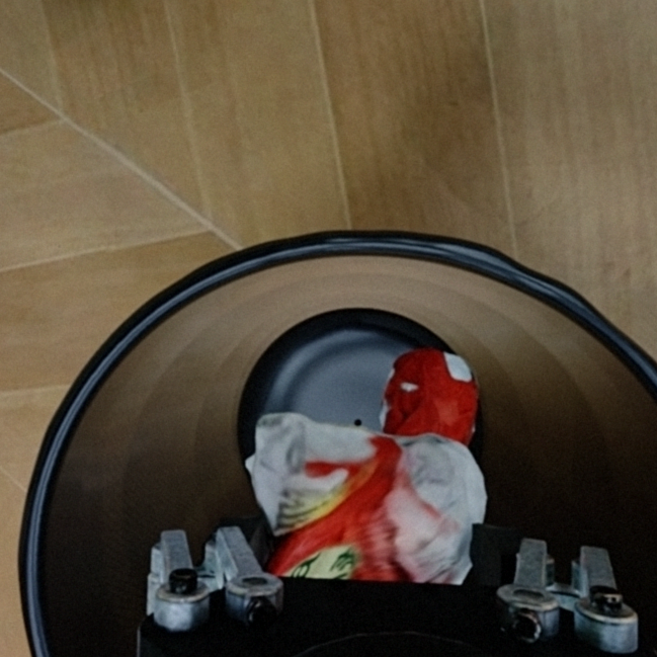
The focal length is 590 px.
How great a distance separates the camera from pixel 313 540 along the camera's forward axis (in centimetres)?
19.0

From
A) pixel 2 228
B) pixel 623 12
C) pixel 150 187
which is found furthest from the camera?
pixel 2 228

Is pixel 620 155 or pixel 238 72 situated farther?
pixel 238 72

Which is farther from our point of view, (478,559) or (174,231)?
(174,231)

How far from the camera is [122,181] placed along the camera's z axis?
1.966ft

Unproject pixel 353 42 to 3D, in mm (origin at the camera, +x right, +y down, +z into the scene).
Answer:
(22, -252, 516)

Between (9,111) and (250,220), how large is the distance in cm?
30.0

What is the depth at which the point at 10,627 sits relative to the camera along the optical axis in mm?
750

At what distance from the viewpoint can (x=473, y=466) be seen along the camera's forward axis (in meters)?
0.21

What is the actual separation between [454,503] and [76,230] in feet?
1.81

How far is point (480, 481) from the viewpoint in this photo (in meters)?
0.21

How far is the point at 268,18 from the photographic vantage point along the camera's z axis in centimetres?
53.2

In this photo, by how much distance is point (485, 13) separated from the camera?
486 millimetres

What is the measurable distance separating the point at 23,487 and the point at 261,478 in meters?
0.63

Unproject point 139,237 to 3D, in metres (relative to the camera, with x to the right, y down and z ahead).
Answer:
(-0.196, -0.094, 0.605)

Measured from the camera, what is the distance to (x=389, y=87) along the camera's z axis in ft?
1.69

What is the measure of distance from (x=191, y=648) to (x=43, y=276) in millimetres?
628

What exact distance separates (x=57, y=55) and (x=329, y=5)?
29.0 centimetres

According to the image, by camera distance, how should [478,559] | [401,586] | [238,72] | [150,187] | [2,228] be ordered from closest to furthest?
[401,586]
[478,559]
[238,72]
[150,187]
[2,228]

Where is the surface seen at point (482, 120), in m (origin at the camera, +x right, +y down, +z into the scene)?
(0.130, -0.175, 0.501)

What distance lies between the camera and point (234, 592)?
11.1 cm

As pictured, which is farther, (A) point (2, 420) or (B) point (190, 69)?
(A) point (2, 420)

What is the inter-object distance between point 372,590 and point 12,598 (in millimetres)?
790
